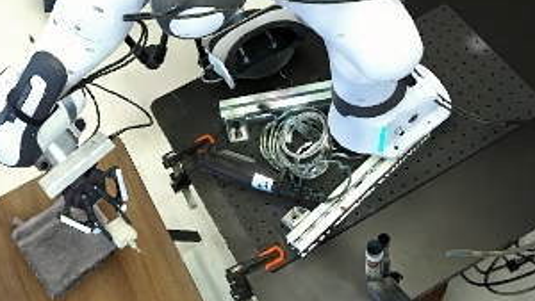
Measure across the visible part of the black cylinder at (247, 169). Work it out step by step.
True span: about 25.1 cm
Endpoints: (200, 154), (326, 196)
Span in pixels = sqrt((326 - 200)^2 + (196 - 154)^2) = 133 px
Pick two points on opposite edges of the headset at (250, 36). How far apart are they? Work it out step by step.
True span: about 9.4 cm
Endpoints: (240, 21), (266, 60)
Span in pixels = sqrt((266 - 240)^2 + (60 - 21)^2) = 47 px
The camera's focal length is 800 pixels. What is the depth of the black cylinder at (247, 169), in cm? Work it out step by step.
Distance = focal length * true span / span in pixels = 800 * 25.1 / 133 = 151.0 cm
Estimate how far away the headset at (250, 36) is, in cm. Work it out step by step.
Distance = focal length * true span / span in pixels = 800 * 9.4 / 47 = 160.0 cm
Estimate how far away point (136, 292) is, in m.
1.509
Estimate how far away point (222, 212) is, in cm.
148.8
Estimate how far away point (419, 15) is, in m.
1.656
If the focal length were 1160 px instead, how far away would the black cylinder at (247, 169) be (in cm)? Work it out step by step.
Distance = focal length * true span / span in pixels = 1160 * 25.1 / 133 = 218.9 cm
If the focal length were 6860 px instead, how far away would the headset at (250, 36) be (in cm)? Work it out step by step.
Distance = focal length * true span / span in pixels = 6860 * 9.4 / 47 = 1372.0 cm
